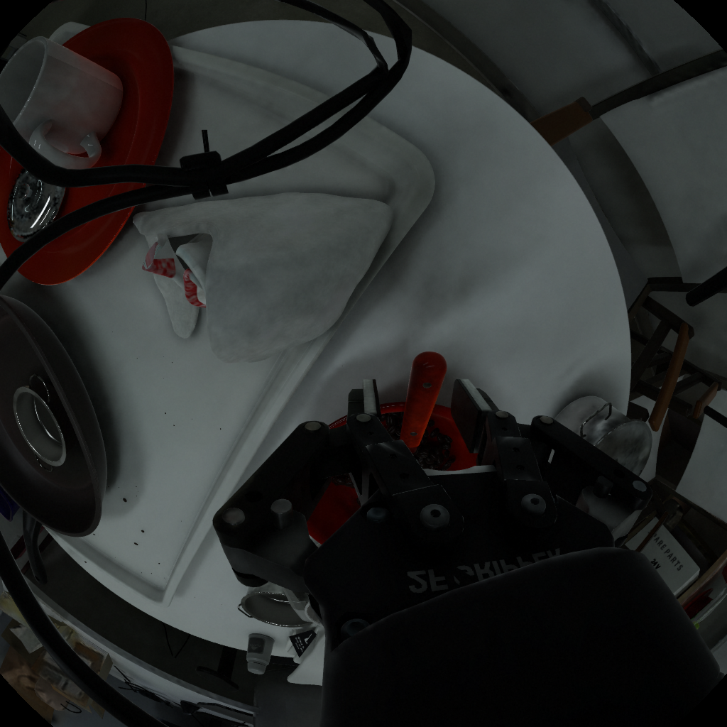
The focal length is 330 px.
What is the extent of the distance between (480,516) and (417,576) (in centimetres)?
2.6

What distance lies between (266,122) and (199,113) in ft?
0.195

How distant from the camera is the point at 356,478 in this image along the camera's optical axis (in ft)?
0.392

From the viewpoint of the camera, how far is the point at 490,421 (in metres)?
0.120

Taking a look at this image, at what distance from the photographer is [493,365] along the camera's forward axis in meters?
0.258

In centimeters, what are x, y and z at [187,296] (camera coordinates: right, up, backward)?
(-11.0, 4.2, -18.4)

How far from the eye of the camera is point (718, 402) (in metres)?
0.547

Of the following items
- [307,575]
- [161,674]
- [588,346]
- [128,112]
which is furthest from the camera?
[161,674]

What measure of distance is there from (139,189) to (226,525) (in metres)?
0.100

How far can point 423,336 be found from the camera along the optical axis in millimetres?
249

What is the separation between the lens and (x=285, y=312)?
0.158 metres

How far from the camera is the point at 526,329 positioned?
24.9 centimetres

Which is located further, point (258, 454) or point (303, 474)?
point (258, 454)

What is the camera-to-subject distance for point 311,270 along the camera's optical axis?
15.7 cm

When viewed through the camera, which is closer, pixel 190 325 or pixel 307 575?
pixel 307 575

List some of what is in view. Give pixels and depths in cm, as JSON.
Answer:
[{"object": "red spoon", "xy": [423, 397], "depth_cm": 17.4}]

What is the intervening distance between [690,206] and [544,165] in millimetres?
517

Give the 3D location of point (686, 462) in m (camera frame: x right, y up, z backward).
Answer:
(1.519, -0.466, -0.966)
